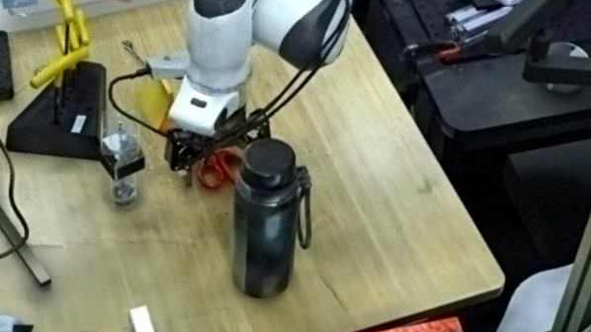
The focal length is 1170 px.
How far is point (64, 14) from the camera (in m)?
1.598
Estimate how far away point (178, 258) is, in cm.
158.8
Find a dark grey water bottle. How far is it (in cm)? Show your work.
Position in the image: (262, 269)
Edges: (233, 229), (311, 232)
Apparent span = sqrt((311 - 233)^2 + (232 - 229)^2) = 78 px
True span ≈ 10.0 cm
Distance from the camera = focal length * true span / apparent span = 1170 * 10.0 / 78 = 150.0 cm
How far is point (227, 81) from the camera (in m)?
1.530
